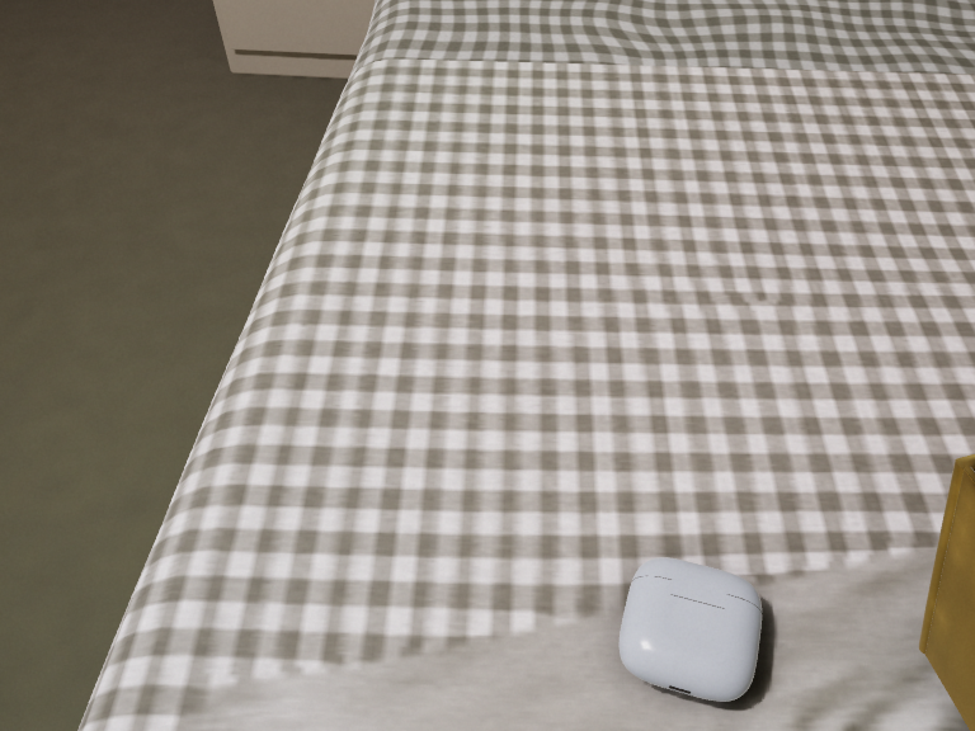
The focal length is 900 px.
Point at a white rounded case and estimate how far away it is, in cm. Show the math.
Location: (702, 605)
Edge pixels: (624, 612), (759, 646)
Apparent size = sqrt((759 - 624)**2 + (646 - 612)**2) = 139 px
Real size ~ 4.9 cm
Distance from the camera = focal length * real size / apparent size = 900 * 4.9 / 139 = 31.7 cm
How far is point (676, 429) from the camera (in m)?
0.416
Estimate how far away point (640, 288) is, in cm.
47.9
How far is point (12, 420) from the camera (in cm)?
128.8
